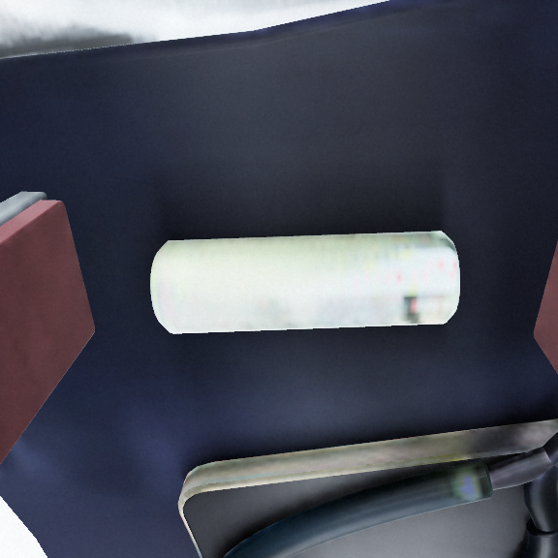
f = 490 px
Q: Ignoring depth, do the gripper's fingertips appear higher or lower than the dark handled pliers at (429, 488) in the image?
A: Higher
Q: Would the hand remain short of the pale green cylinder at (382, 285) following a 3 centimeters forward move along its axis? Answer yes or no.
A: No
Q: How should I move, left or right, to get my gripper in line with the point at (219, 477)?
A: Left
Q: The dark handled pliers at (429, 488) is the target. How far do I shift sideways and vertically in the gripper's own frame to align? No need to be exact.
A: 0.03 meters to the right; 0.08 meters down
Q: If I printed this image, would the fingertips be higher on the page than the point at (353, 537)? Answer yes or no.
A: Yes
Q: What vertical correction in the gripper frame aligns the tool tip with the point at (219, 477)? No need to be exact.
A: 0.08 meters down
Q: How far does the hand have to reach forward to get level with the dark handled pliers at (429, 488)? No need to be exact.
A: Approximately 0.02 meters
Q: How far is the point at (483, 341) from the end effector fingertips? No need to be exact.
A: Approximately 0.07 meters
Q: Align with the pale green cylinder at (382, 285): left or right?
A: Right
